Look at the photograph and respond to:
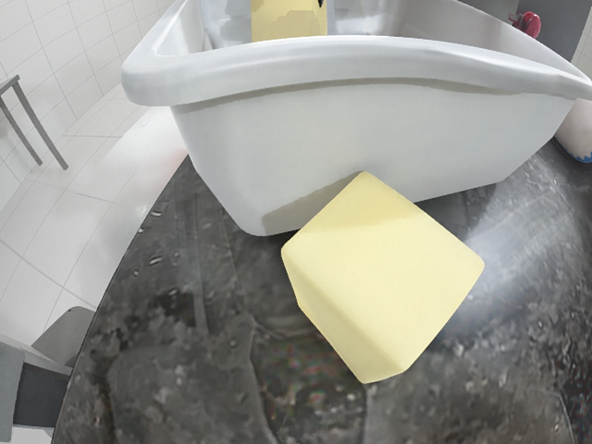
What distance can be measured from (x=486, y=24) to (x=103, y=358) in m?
0.49

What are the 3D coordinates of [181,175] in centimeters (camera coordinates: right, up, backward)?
(-11.6, 4.7, -26.1)

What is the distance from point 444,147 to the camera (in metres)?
0.14

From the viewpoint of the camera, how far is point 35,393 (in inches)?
9.50

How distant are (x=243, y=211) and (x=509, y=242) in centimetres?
23.9

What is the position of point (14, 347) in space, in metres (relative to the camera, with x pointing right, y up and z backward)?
(-0.411, -0.183, -0.220)

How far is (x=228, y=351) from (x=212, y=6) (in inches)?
17.88

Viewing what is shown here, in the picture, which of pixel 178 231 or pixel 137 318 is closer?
pixel 137 318

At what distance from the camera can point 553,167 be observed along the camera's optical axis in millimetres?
273

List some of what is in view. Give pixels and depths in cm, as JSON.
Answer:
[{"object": "yellow butter block", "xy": [409, 269], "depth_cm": 10.7}]

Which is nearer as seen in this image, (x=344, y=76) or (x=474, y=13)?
(x=344, y=76)

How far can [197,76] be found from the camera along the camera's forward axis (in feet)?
0.23

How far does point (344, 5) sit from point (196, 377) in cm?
54.0

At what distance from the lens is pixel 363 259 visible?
4.33 inches

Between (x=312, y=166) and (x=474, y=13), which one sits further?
(x=474, y=13)

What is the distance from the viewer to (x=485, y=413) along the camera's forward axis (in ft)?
0.42

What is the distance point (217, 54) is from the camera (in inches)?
2.77

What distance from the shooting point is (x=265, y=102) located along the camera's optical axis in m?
0.10
